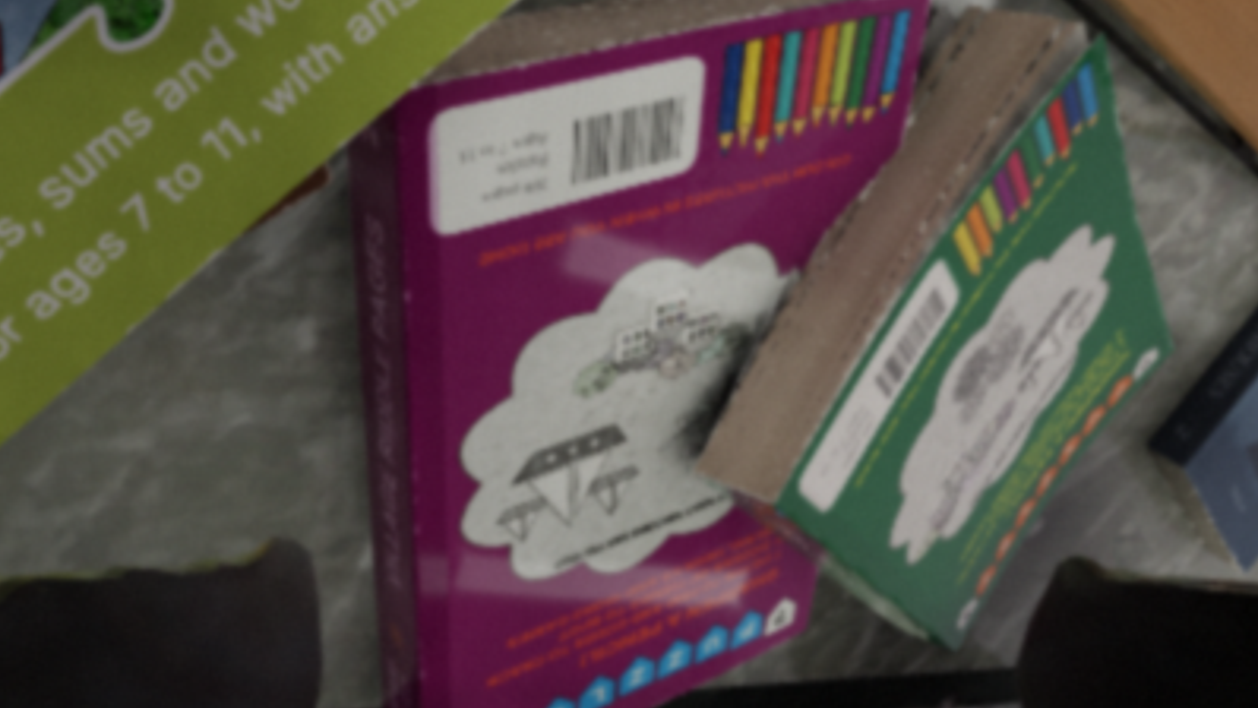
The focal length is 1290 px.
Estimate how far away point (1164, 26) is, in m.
0.36
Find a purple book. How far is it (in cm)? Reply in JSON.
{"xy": [557, 564], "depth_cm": 31.1}
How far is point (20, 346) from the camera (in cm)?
19.2
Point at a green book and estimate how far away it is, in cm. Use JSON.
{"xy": [836, 447], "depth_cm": 29.8}
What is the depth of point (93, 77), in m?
0.18
